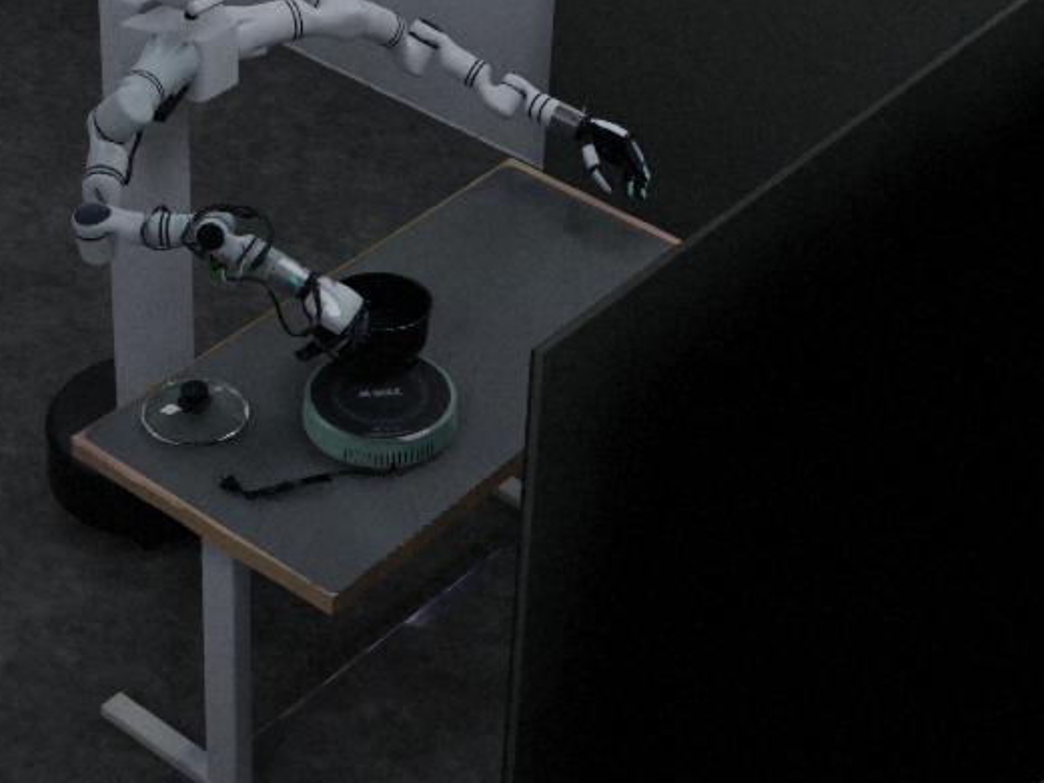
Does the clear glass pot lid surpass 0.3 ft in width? yep
